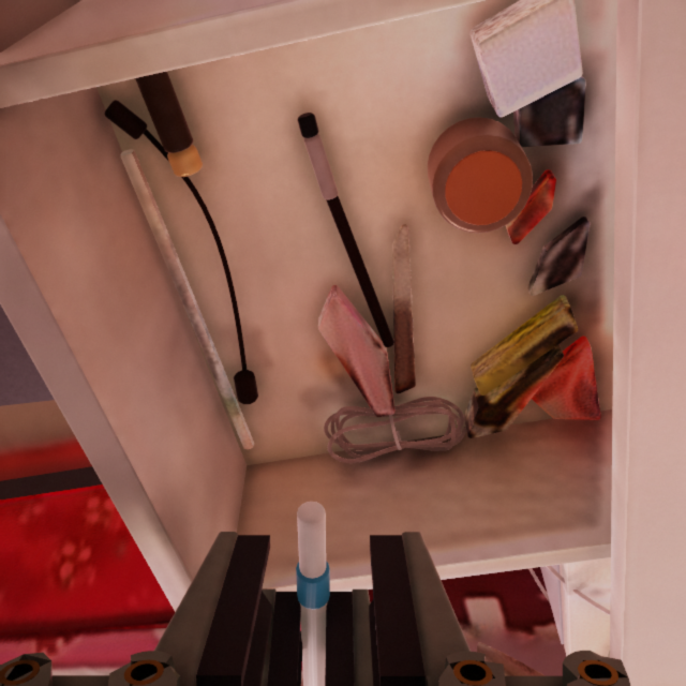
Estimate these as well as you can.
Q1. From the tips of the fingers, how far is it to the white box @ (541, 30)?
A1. Close to 21.8 cm.

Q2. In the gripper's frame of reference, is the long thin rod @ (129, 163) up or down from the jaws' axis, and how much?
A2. The gripper should go 9.9 cm up.

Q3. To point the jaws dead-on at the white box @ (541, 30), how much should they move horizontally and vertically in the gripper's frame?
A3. Move the gripper 8.1 cm right and 14.7 cm up.

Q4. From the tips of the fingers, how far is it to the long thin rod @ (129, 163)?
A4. Close to 22.4 cm.

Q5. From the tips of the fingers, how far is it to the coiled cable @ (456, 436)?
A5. Close to 25.2 cm.

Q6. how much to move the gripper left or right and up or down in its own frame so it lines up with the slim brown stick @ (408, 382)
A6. You'd move 4.2 cm right and 1.7 cm down.

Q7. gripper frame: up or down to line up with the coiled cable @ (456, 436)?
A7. The gripper should go down.

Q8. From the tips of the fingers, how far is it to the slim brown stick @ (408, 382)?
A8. Close to 23.6 cm.

